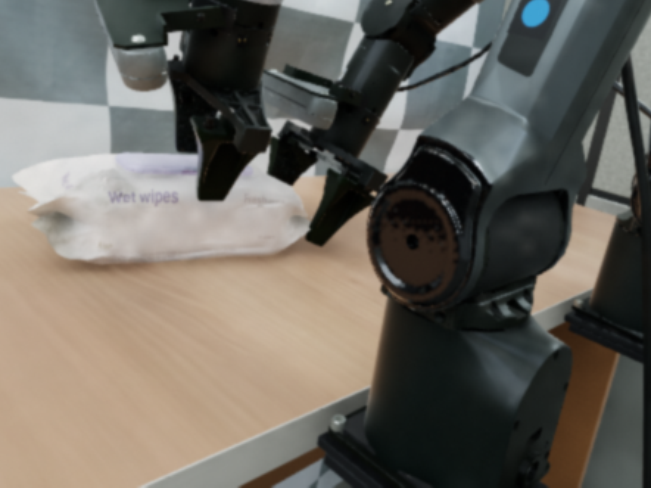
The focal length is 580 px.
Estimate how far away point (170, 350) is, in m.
0.35
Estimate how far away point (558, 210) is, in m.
0.29
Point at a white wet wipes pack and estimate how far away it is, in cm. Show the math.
Location: (100, 204)
Endpoints: (28, 211), (301, 202)
Size in pixels = sqrt((301 - 28)^2 + (211 - 202)^2) = 273 px
Real size: about 21.2 cm
Distance from the camera = focal length * real size / size in pixels = 580 * 21.2 / 273 = 45.0 cm
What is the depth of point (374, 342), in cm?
40.3
